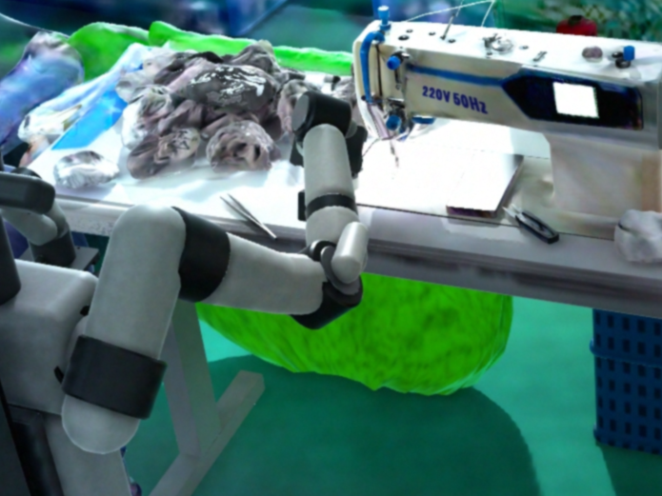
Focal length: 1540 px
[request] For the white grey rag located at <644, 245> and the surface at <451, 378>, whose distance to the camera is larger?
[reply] That would be the surface at <451, 378>.
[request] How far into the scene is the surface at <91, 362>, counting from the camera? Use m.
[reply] 1.53 m or so.
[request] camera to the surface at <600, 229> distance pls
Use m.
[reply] 2.10 m or so.
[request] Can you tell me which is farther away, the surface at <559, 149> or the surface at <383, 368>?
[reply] The more distant is the surface at <383, 368>.
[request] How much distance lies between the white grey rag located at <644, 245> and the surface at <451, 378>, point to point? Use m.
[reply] It comes to 0.99 m.
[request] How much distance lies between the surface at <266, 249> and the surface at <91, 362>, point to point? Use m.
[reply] roughly 0.24 m
